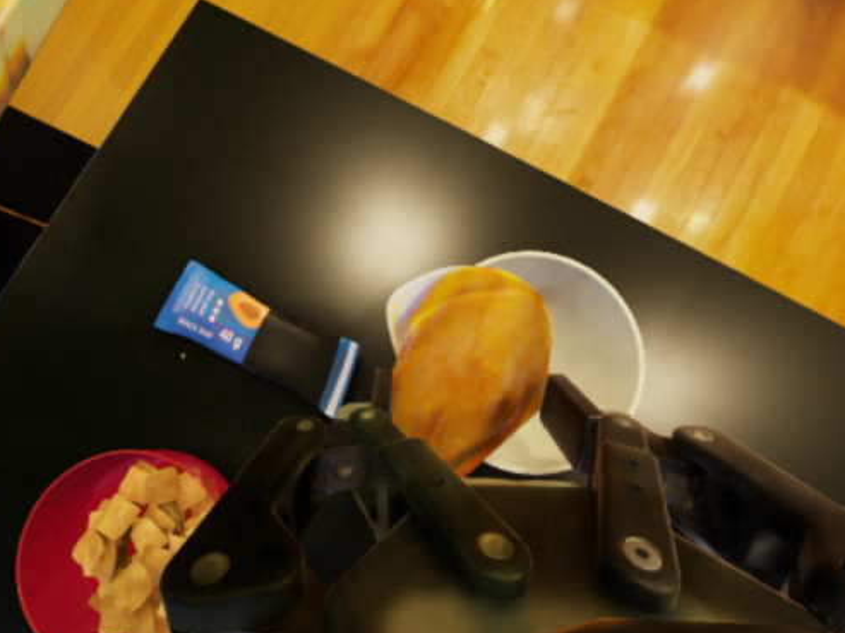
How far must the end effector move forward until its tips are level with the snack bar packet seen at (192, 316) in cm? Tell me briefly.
About 9.1 cm along the axis.
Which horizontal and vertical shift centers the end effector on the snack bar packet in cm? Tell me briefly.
Jog 16.5 cm to the left and 0.6 cm up.
